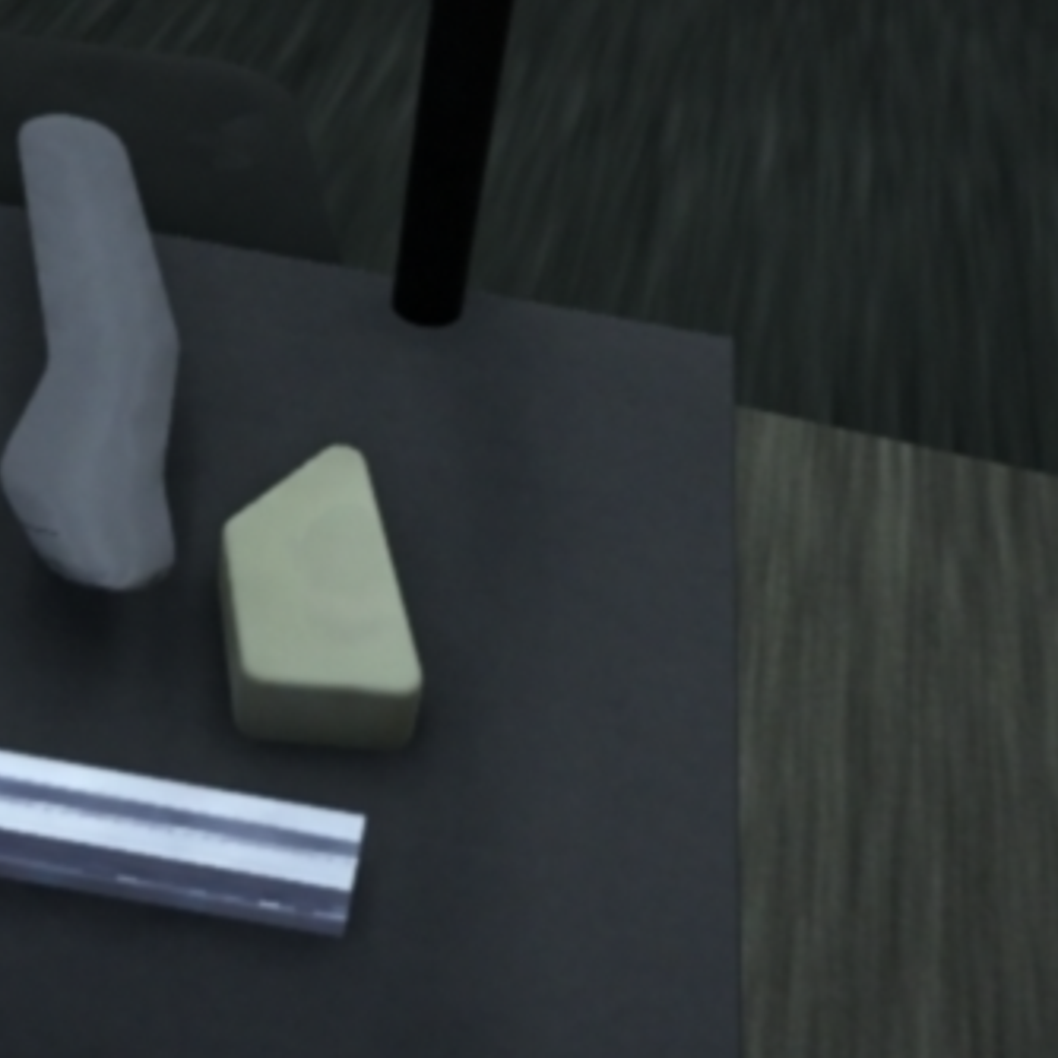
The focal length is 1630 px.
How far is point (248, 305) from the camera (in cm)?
65.2
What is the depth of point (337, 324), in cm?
65.2
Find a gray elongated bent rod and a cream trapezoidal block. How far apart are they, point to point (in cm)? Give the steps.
Gray elongated bent rod: at (109, 315), depth ≈ 56.1 cm
Cream trapezoidal block: at (334, 641), depth ≈ 49.8 cm
Difference in the image plane ≈ 13.4 cm
Depth difference = 56.1 - 49.8 = 6.3 cm
Total distance = √(difference in the image plane² + depth difference²) = √(13.4² + 6.3²) = 14.8 cm
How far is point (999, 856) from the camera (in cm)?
164.6
